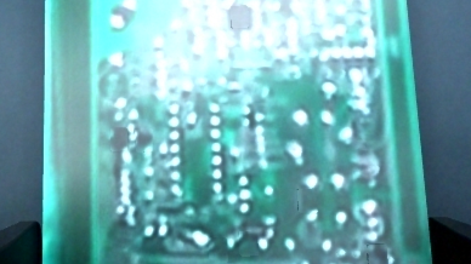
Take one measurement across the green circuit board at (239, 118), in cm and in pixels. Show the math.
Physical size ≈ 8.3 cm
Edge pixels: (44, 118), (417, 118)
Apparent size = 417 - 44 = 373 px
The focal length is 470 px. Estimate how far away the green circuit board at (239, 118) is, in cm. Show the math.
Distance from the camera = focal length * physical size / apparent size = 470 * 8.3 / 373 = 10.5 cm
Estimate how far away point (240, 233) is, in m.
0.100
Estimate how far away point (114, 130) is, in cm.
10.4
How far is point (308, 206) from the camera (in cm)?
10.0
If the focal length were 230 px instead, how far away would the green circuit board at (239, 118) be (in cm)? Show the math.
Distance from the camera = focal length * physical size / apparent size = 230 * 8.3 / 373 = 5.1 cm
